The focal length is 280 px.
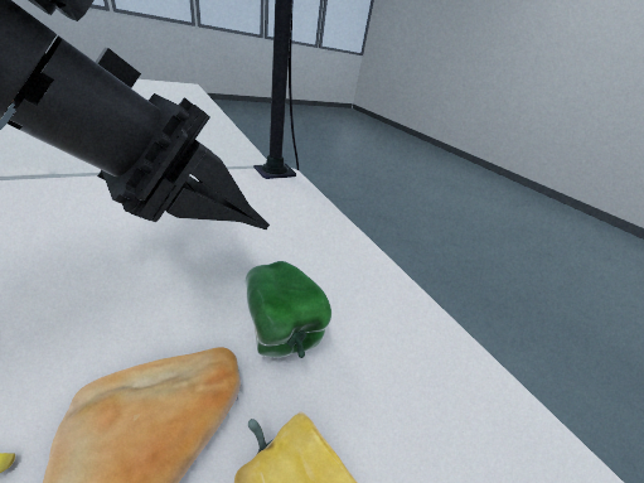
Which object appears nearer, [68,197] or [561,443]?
[561,443]

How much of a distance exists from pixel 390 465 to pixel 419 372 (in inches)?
3.35

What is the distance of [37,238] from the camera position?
32.9 centimetres

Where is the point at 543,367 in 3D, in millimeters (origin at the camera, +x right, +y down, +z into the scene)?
(1019, 581, 1266)

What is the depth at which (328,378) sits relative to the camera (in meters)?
0.243

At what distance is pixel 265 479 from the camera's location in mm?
137

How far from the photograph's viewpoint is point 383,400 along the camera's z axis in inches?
9.27

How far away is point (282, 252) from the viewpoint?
14.82 inches

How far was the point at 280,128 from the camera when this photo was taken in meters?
0.534

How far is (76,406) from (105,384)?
0.060 ft

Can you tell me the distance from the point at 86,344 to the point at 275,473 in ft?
0.669

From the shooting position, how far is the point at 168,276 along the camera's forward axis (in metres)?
0.311

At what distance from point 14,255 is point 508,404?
0.525m

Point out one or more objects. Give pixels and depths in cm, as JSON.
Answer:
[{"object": "green pepper", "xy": [301, 307], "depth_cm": 22.3}]

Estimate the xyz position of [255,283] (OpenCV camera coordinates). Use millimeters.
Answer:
(-58, 36, 239)

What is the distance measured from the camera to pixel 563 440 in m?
0.231

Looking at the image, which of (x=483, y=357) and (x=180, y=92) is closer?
(x=483, y=357)

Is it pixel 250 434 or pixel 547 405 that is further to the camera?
pixel 547 405
